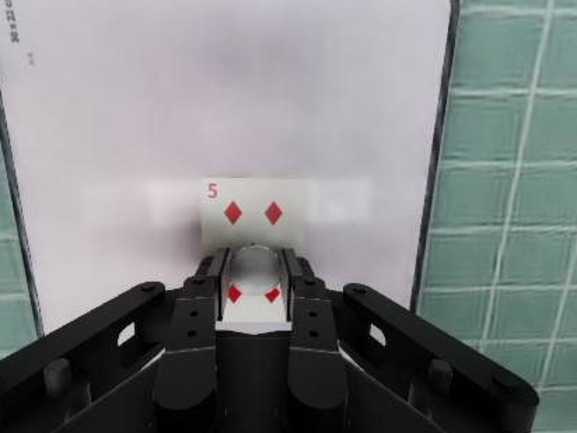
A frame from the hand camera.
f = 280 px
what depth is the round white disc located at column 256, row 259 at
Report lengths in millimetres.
149

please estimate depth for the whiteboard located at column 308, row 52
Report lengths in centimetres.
13.6

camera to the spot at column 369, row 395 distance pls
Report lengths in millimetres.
67

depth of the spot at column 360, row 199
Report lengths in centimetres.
16.0

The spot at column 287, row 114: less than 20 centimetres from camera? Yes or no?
Yes

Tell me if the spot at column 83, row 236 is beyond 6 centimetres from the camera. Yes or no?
Yes

